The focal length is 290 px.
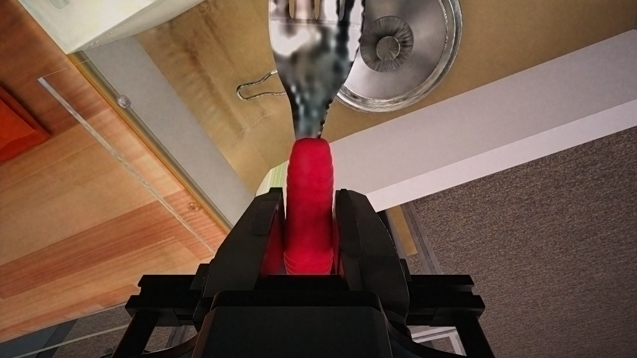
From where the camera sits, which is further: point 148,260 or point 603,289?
point 603,289

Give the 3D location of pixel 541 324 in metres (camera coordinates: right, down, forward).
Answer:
(0.991, 0.648, 1.284)

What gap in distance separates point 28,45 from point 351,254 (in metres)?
0.17

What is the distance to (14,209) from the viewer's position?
0.619ft

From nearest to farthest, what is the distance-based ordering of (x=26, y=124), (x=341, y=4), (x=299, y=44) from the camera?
(x=299, y=44), (x=26, y=124), (x=341, y=4)

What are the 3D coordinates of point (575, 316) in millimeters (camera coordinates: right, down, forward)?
(1105, 591, 1245)

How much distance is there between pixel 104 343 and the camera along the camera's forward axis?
134.1 centimetres

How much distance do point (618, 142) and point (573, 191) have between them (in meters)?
0.16

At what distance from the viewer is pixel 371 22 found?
188 mm

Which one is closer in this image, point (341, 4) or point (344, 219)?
point (344, 219)

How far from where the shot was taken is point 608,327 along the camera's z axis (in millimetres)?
1305

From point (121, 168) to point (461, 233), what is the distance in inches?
38.99

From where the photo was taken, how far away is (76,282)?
23.4cm

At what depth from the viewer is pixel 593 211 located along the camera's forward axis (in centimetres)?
89.9

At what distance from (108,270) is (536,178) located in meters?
0.99

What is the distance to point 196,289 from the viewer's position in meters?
0.08

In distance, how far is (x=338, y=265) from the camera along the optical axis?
3.57 inches
